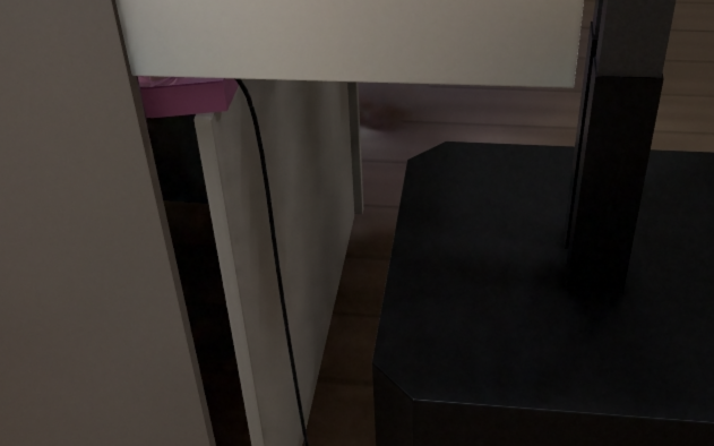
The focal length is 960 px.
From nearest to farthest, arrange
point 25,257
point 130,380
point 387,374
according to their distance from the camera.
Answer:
1. point 25,257
2. point 130,380
3. point 387,374

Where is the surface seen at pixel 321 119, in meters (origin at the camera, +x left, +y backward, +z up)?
(0.055, -1.503, 0.160)

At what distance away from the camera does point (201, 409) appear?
45.11 inches

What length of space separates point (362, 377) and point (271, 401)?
376mm

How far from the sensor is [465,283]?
1.412 meters

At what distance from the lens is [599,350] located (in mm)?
1295

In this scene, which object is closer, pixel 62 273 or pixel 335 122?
pixel 62 273

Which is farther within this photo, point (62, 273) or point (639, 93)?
point (639, 93)

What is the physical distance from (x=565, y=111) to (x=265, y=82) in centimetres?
123.8

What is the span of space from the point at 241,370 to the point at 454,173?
638mm

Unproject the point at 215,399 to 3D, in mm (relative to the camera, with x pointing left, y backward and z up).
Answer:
(233, -1568, -289)

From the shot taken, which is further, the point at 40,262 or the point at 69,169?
the point at 40,262

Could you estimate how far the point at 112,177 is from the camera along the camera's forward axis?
3.077 feet

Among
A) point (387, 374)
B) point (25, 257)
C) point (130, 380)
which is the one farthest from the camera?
point (387, 374)

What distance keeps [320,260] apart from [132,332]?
529 millimetres

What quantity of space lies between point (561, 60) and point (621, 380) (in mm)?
585

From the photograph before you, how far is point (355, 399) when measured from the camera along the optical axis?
1555mm

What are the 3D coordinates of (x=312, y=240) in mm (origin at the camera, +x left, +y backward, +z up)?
(68, -1479, -27)

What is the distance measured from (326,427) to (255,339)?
0.429 m

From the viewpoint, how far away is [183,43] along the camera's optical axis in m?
0.844

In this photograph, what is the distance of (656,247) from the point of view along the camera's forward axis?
1.457 m

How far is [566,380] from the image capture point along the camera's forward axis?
1255mm

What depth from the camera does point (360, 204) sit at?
6.312 ft
